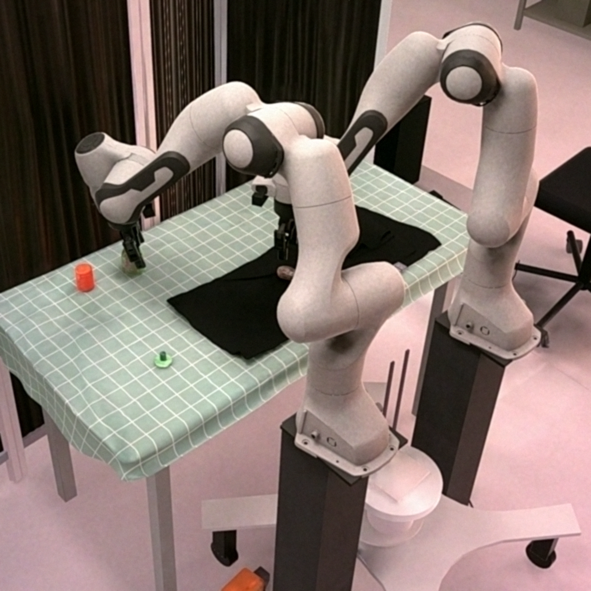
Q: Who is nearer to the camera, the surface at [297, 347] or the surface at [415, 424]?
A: the surface at [297, 347]
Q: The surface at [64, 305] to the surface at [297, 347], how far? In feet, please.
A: 1.8 feet
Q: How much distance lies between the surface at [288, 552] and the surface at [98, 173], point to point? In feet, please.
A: 3.2 feet
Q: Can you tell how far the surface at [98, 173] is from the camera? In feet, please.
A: 6.4 feet
